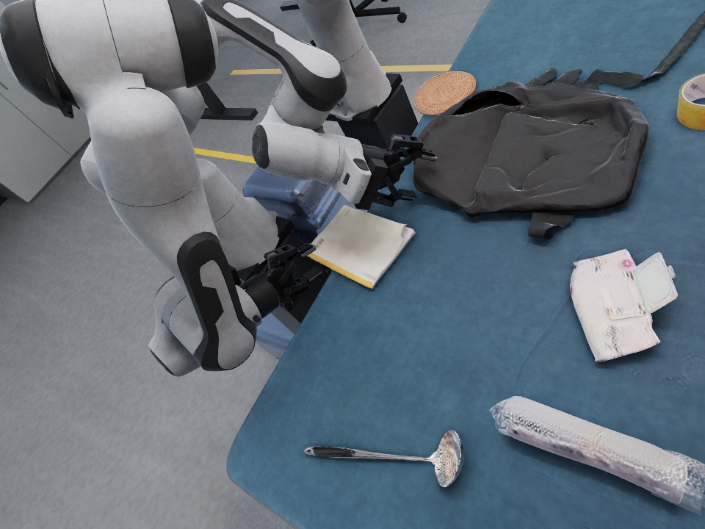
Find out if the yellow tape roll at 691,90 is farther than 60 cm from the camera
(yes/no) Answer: Yes
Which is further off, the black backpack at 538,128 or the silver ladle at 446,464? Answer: That's the black backpack.
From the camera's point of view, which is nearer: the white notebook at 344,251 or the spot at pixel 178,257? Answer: Pretty sure it's the spot at pixel 178,257.
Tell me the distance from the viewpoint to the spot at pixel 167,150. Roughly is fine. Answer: The depth is 55 cm.
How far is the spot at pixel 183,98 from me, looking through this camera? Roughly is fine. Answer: The depth is 85 cm.
